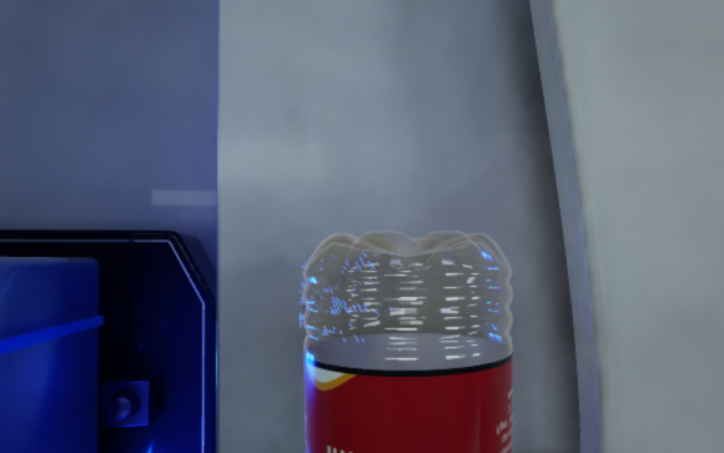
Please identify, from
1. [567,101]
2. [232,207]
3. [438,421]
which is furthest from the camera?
[232,207]

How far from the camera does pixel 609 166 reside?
154 mm

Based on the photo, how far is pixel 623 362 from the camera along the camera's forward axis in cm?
15.1

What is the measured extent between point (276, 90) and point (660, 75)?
0.453 ft

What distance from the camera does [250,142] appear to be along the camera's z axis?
20.4cm

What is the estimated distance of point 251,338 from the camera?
0.656 ft

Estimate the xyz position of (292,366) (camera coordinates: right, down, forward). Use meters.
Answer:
(-0.027, 0.055, 0.201)

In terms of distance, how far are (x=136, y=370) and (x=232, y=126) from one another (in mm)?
665

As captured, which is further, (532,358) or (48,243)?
(48,243)

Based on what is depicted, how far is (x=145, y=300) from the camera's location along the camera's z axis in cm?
76.3

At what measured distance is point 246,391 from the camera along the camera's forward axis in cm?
19.9

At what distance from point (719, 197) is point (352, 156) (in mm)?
131

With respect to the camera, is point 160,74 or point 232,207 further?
point 160,74

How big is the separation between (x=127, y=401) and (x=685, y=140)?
0.745 metres

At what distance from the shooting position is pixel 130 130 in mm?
919

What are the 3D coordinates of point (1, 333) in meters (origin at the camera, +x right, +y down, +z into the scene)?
(-0.357, 0.108, 0.531)

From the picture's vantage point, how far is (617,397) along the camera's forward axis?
15.0 cm
